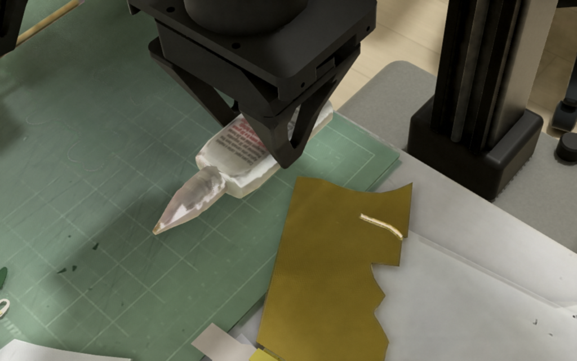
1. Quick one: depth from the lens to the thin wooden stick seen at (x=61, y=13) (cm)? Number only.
48.5
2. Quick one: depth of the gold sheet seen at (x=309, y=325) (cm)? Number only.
37.2
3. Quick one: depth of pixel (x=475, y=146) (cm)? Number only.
100.6
